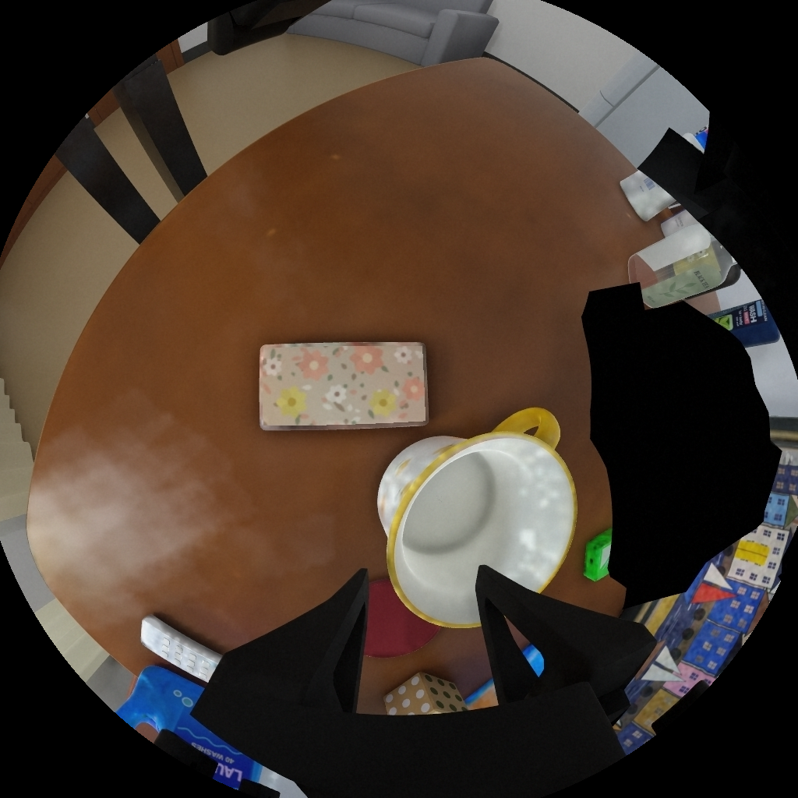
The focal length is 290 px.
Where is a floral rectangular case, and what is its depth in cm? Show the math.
Location: (301, 390)
Endpoints: (259, 387), (427, 383)
Span in the image = sqrt((427 - 259)^2 + (387 - 383)^2) = 168 px
Actual span: about 10.5 cm
Distance from the camera = focal length * actual span / span in the image = 290 * 10.5 / 168 = 18.1 cm
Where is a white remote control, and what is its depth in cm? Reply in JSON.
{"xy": [191, 653], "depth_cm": 13.5}
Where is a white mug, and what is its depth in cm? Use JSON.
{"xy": [503, 510], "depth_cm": 18.6}
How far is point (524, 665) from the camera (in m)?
0.064
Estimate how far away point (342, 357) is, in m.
0.176
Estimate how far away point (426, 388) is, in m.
0.186
